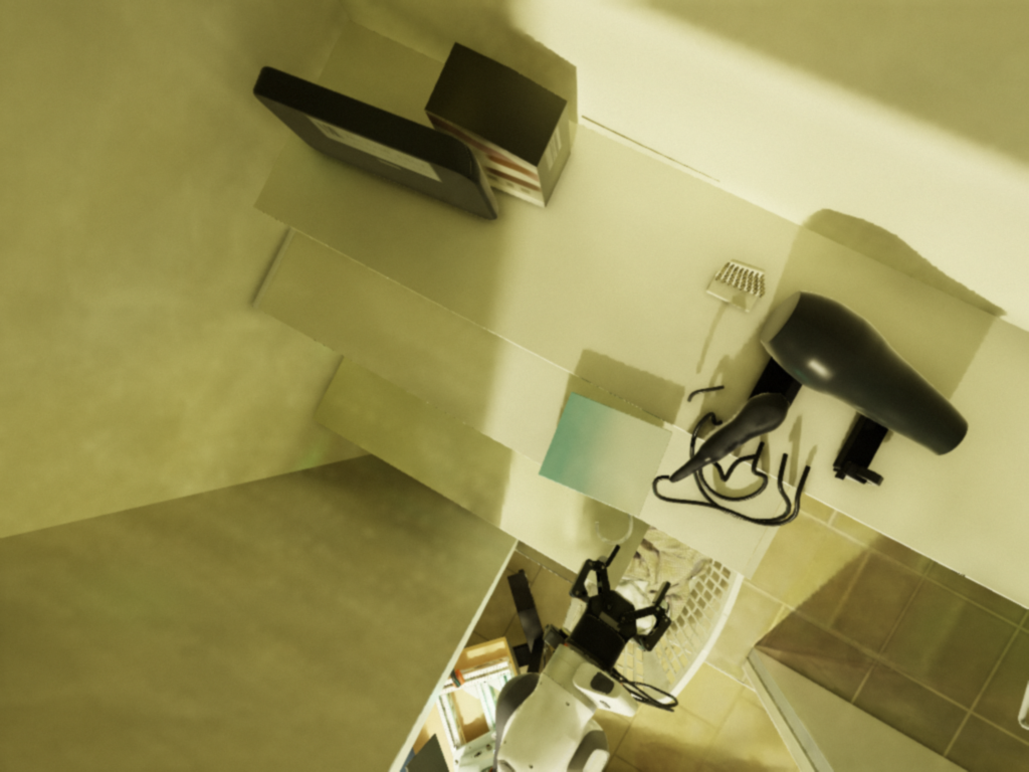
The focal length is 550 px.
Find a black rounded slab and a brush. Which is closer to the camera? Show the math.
Black rounded slab: pixel (426, 168), depth ~ 60.0 cm
Brush: pixel (730, 286), depth ~ 66.7 cm
Compare the depths: 60.0 < 66.7
Answer: black rounded slab
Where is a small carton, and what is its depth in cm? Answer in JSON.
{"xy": [522, 160], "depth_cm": 58.1}
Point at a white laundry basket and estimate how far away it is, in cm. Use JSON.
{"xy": [652, 677], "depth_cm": 175.4}
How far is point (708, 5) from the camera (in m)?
0.423
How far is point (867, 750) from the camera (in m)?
1.464
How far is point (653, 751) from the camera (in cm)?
226.4
